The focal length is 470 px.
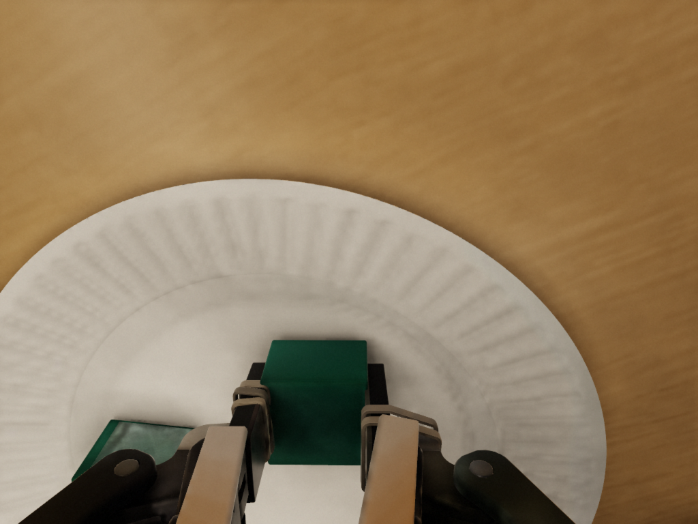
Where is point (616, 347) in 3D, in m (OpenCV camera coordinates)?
(0.095, 0.030, 0.168)

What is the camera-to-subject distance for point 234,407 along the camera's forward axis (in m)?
0.13

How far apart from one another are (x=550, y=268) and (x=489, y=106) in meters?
0.06

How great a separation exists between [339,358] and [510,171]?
0.256ft

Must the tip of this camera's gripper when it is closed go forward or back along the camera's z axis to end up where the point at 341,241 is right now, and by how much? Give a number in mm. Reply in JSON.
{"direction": "back", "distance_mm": 23}

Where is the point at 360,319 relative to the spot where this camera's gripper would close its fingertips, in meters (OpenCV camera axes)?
(0.014, -0.023, 0.001)

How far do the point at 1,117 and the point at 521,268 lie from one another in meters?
0.17

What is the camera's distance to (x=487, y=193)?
0.479 feet

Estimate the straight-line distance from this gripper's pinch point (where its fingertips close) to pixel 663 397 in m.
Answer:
0.13

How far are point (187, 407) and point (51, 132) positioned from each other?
103 millimetres

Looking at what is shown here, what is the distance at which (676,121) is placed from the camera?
13.8cm

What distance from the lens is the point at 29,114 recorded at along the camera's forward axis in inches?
5.40

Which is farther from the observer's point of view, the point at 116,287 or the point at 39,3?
the point at 116,287

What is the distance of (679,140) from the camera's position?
140 millimetres

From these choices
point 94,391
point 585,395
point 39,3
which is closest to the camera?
point 39,3

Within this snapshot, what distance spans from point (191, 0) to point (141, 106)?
32mm

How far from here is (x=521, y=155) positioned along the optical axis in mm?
142

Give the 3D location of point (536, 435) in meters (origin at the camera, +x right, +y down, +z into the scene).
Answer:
(0.063, 0.059, 0.160)

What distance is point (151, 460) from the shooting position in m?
0.11

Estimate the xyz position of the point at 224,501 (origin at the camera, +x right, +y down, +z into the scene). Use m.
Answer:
(-0.024, 0.045, 0.089)

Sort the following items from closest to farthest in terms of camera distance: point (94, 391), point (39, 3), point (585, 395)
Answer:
point (39, 3)
point (585, 395)
point (94, 391)

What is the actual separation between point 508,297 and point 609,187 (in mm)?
49

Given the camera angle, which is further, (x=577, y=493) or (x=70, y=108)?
(x=577, y=493)

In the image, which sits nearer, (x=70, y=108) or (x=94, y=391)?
(x=70, y=108)

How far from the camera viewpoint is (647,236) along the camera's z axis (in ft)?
0.50

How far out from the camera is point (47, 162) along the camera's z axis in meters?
0.14

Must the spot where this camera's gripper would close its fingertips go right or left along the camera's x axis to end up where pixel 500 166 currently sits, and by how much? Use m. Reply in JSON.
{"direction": "right", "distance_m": 0.056}
